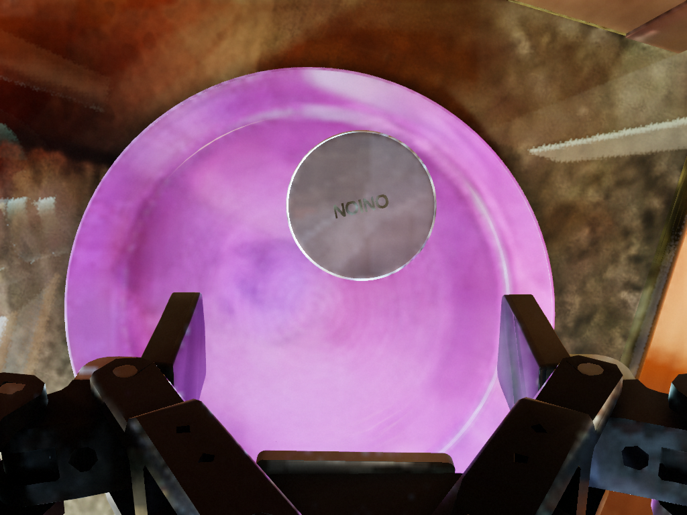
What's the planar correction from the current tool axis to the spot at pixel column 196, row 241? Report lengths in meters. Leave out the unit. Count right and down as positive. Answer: (-0.061, 0.024)
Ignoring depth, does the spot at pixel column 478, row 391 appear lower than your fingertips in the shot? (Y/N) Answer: Y
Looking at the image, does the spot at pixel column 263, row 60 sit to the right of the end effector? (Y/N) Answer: N
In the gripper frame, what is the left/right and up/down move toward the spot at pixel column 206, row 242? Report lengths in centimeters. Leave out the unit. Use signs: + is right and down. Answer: (-5.8, 2.4)
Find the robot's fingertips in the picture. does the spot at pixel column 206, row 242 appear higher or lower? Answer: higher
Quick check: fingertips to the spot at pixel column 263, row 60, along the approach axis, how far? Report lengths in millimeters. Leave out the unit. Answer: 150
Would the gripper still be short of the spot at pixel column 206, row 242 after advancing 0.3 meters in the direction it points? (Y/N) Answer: N
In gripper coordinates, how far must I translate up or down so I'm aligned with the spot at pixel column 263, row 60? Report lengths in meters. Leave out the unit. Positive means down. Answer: -0.044
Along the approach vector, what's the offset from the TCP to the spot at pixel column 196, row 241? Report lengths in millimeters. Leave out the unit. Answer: 129
